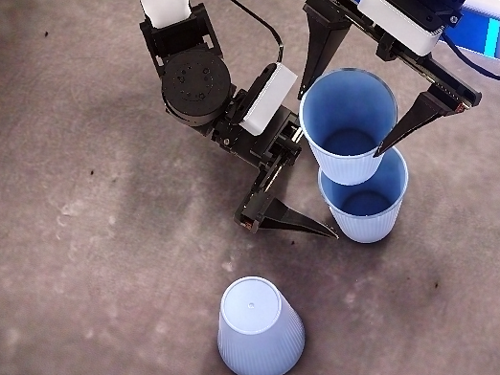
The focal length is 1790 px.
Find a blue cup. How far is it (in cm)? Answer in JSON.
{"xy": [355, 127], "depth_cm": 160.7}
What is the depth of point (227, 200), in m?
1.753
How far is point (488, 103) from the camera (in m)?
1.771
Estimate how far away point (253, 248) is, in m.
1.734
